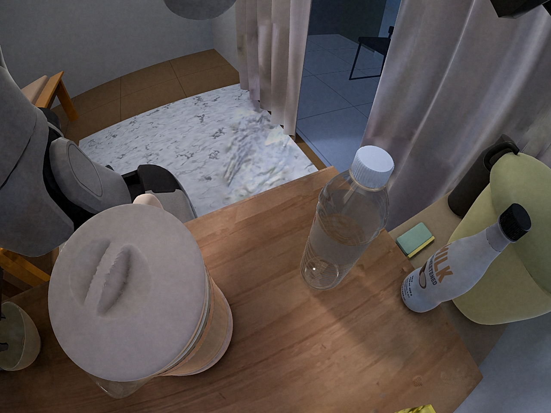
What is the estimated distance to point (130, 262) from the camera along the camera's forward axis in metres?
0.168

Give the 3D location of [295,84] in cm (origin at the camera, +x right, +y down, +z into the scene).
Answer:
(11.6, -68.9, 133.3)

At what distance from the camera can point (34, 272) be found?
747 mm

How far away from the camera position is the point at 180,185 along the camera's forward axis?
965mm

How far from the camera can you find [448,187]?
65.3 cm

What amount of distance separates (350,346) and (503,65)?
0.696m

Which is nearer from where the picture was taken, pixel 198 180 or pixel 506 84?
pixel 506 84

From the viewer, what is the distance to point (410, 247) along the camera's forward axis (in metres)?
0.414

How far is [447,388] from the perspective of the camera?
25.1cm

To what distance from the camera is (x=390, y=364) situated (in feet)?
0.929

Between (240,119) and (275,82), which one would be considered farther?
(240,119)

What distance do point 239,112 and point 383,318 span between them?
1.751 metres

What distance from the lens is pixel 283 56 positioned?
1.293 m

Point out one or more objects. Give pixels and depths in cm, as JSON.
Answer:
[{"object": "white drink bottle", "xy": [452, 259], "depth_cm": 23.5}, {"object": "clear plastic bottle", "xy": [347, 228], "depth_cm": 20.4}]

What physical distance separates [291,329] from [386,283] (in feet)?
0.530

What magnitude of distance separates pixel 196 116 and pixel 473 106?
172.8cm

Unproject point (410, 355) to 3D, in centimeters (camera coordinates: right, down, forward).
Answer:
(19.3, 21.4, 28.8)

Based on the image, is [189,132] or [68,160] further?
[189,132]
